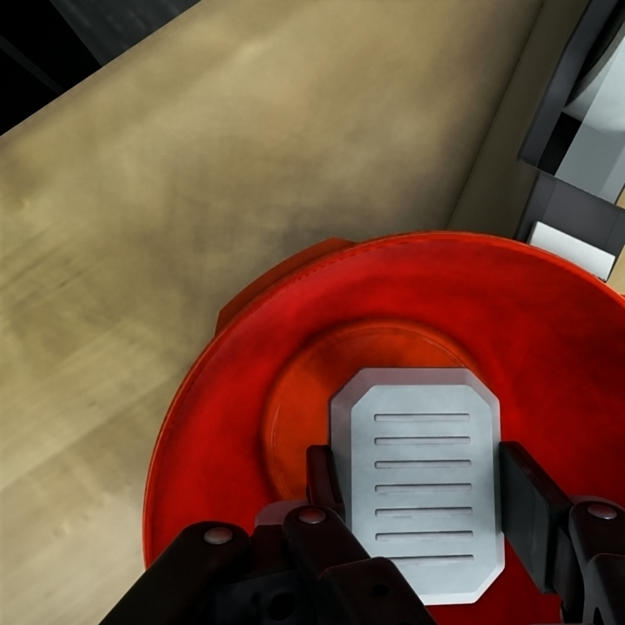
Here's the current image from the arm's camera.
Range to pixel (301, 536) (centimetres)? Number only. 11
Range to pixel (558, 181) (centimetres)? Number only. 16
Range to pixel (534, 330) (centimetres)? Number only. 18
